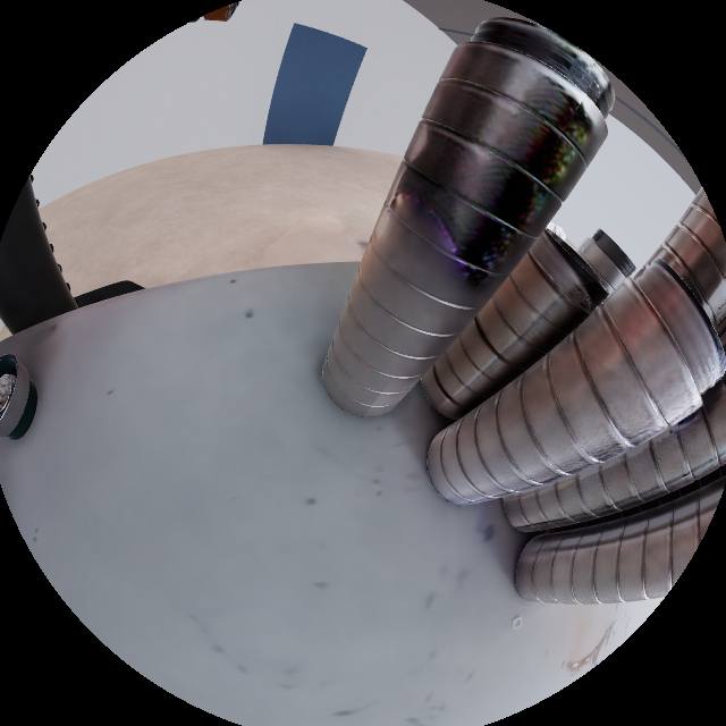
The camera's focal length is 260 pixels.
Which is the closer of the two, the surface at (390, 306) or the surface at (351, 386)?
The surface at (390, 306)
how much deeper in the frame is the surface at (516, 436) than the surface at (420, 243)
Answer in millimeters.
24 millimeters
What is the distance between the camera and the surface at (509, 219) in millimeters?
70 millimeters
